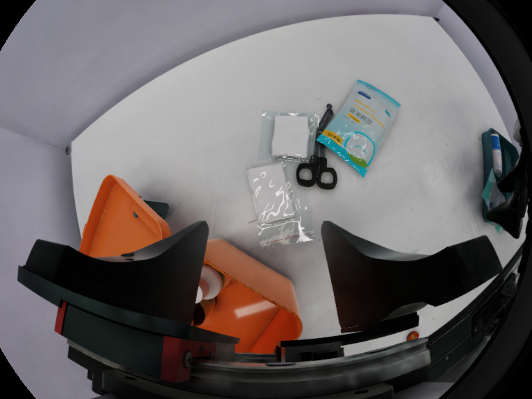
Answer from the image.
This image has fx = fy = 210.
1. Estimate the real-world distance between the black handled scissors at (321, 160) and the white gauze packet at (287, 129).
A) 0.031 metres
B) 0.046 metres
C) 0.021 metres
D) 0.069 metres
D) 0.069 metres
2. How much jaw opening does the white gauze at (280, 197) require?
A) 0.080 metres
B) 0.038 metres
A) 0.080 metres
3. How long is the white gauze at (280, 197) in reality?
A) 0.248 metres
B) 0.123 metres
B) 0.123 metres
